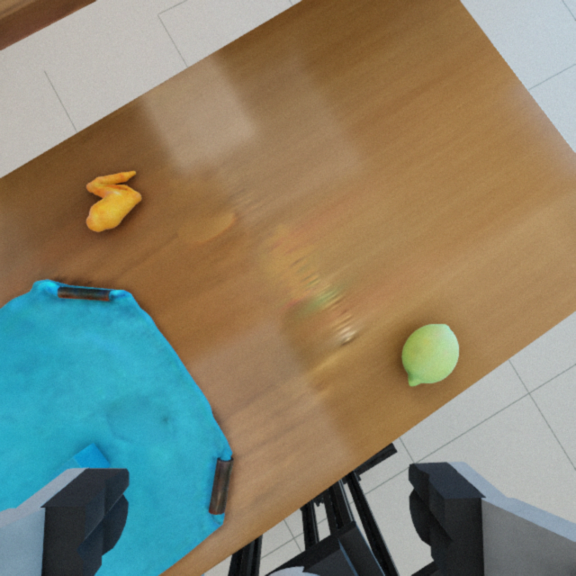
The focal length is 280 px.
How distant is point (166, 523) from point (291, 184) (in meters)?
0.368

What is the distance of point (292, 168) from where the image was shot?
0.304m

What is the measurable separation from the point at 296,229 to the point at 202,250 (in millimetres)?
103

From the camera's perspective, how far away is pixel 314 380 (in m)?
0.287

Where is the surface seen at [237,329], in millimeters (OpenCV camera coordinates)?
(-53, 44, 289)

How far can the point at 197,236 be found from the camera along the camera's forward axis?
0.296m

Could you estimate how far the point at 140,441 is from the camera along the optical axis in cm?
27.7

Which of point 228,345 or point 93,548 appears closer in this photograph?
point 93,548

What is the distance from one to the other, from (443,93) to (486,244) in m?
0.179

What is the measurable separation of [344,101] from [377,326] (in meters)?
0.254

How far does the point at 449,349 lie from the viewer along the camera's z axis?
246mm

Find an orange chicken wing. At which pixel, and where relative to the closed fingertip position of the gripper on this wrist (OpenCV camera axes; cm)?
(108, 219), offset (-17.4, -12.6, 19.6)

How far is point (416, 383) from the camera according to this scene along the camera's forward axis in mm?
260

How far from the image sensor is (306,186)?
303mm

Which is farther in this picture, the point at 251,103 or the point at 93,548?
the point at 251,103

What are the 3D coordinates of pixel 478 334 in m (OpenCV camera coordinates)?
(0.202, 0.049, 0.293)

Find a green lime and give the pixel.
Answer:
[424,355]

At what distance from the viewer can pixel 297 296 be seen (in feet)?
0.962
